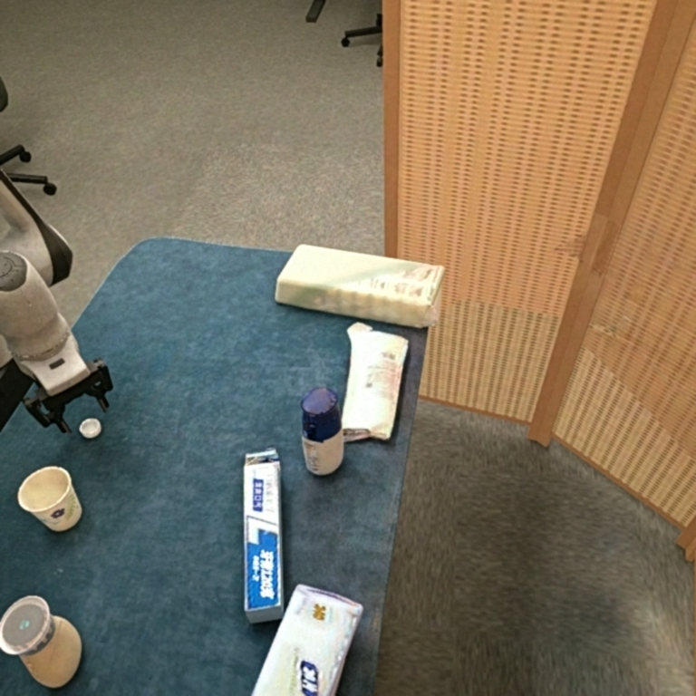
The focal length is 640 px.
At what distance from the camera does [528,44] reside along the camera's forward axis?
45.49 inches

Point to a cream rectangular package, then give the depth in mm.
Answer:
(367, 274), 1276 mm

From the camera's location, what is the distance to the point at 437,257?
1.597m

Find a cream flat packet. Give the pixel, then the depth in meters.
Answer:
(382,358), 1.193 meters

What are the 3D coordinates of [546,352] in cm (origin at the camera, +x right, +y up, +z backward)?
(53.3, -1.1, -171.7)

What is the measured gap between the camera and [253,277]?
138.6 cm

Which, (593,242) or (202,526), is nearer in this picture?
(202,526)

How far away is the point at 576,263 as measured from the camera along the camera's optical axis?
4.830ft

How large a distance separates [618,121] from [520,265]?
0.411 m

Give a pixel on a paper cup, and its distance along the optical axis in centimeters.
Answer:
(46,494), 100.1 centimeters

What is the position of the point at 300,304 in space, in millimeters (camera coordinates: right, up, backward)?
(-98, 90, -1307)

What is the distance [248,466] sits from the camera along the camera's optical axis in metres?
1.011

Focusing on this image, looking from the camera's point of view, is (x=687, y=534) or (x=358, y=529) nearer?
(x=358, y=529)

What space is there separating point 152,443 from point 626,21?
42.54 inches

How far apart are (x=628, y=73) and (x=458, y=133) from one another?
0.335 metres

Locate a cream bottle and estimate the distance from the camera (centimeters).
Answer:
[51,662], 79.2 centimeters

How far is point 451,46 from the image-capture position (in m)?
1.203

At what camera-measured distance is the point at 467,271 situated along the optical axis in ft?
5.244

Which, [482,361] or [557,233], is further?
[482,361]

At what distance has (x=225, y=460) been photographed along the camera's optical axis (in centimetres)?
107.3

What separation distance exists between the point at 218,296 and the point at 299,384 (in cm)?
30.4

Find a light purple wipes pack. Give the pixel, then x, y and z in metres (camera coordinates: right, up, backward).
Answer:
(291,661), at (-0.068, -0.374, -0.761)
